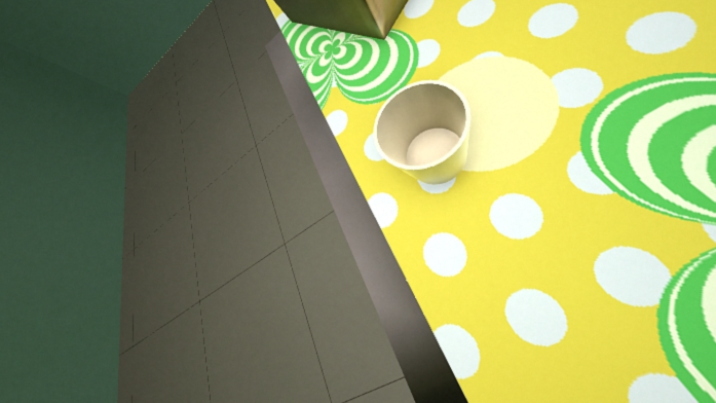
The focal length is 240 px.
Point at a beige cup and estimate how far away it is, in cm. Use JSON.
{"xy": [404, 139], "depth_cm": 16.5}
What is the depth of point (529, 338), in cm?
12.3
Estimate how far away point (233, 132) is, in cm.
145.6
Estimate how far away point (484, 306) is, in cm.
13.4
